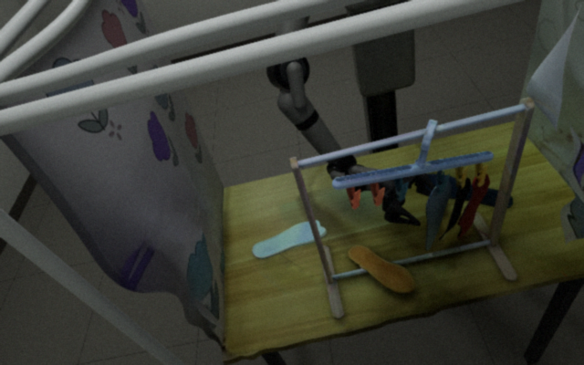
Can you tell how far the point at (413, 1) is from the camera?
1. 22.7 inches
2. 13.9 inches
2
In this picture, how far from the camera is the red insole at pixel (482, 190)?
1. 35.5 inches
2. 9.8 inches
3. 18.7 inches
1
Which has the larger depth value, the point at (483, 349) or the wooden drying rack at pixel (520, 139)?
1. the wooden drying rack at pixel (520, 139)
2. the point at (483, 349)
2
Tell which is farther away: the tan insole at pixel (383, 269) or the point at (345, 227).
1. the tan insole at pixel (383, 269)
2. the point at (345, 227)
2
